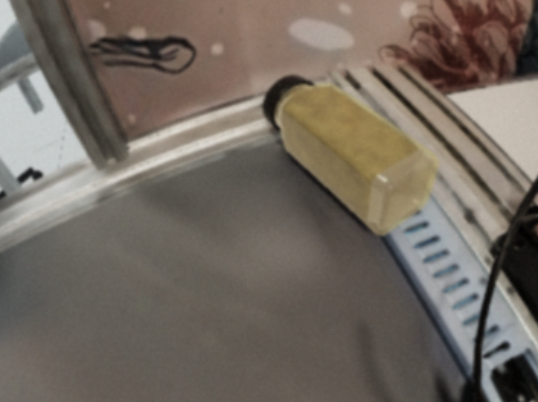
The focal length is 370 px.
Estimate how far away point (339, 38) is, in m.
0.300
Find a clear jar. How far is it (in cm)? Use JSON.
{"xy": [337, 153], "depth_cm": 20.0}
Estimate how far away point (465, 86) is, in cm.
40.0
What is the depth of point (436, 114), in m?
0.290
